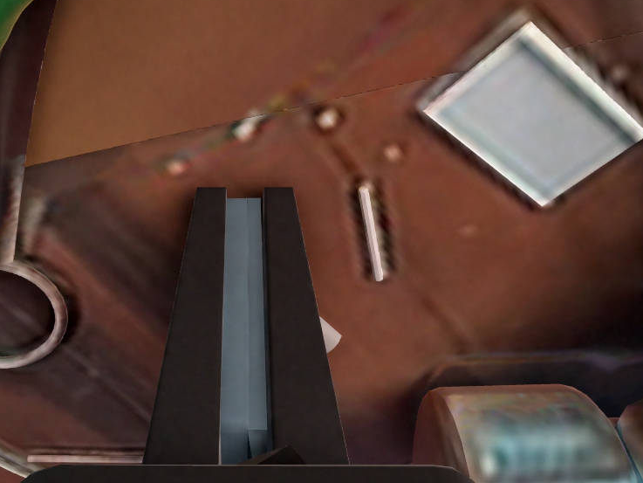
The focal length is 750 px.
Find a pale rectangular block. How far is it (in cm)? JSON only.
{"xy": [574, 122], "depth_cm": 9.9}
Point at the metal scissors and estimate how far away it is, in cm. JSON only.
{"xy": [5, 114], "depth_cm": 9.6}
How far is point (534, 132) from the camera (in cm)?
10.0
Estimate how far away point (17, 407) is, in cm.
14.1
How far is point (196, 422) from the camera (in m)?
0.08
